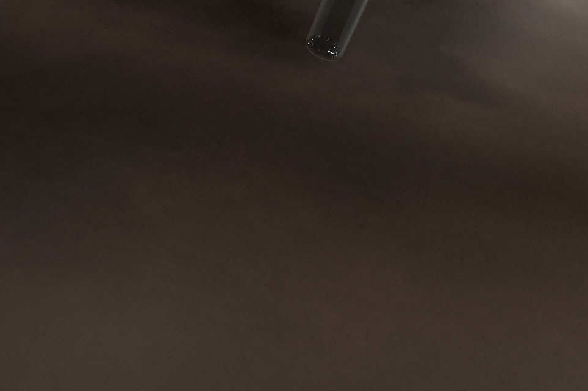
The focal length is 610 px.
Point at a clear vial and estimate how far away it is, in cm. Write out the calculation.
Location: (333, 19)
Opposite edges: (315, 15), (353, 33)
Span in the image = √((353 - 315)² + (33 - 15)²) = 42 px
True span ≈ 2.7 cm
Depth = focal length × true span / span in the image = 610 × 2.7 / 42 = 39.2 cm
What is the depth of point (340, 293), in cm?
26.7
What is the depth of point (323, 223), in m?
0.29
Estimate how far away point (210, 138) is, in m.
0.31
